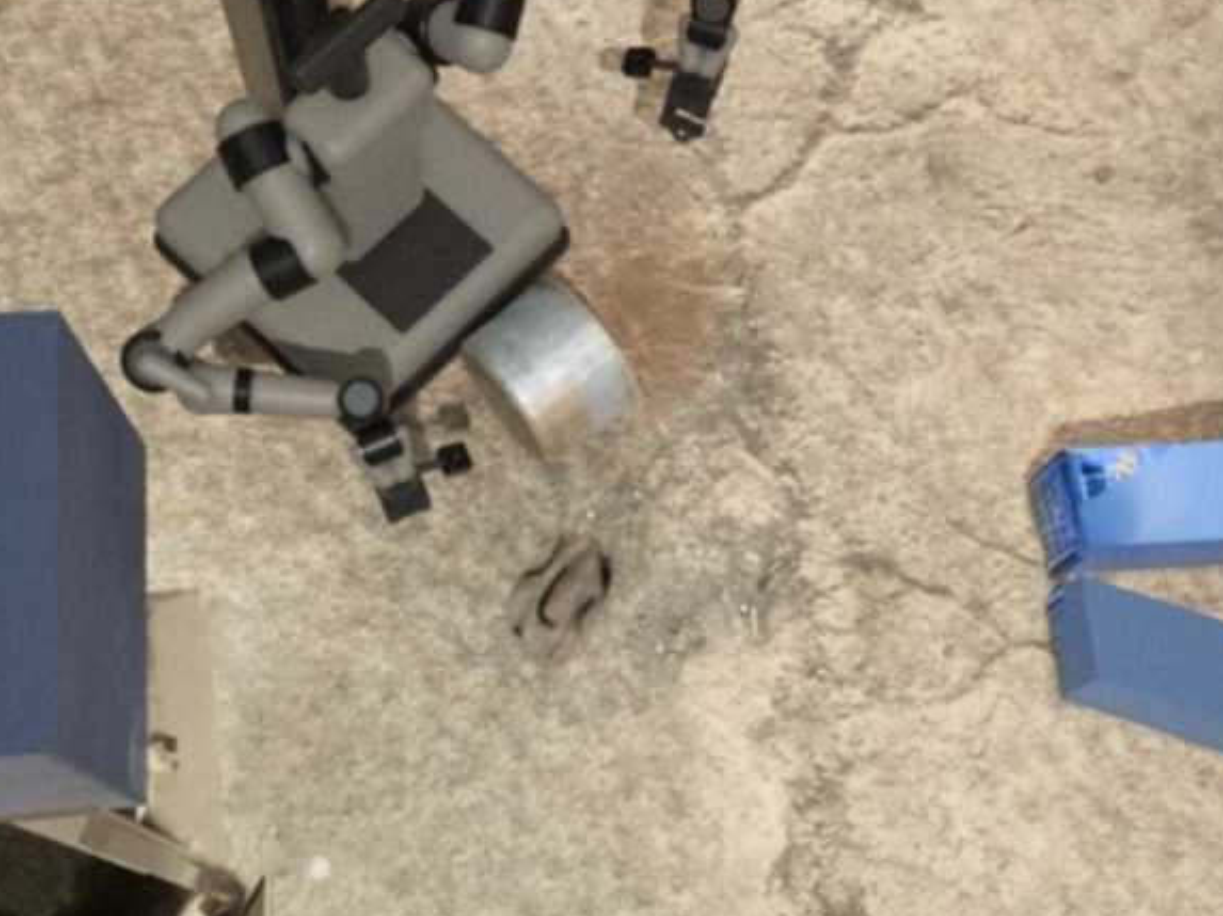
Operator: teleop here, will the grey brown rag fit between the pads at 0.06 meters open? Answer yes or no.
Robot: no
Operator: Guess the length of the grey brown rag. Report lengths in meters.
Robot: approximately 0.2 meters
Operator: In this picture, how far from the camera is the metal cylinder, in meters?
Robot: approximately 2.6 meters
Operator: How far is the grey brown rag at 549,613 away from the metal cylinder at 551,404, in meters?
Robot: approximately 0.3 meters
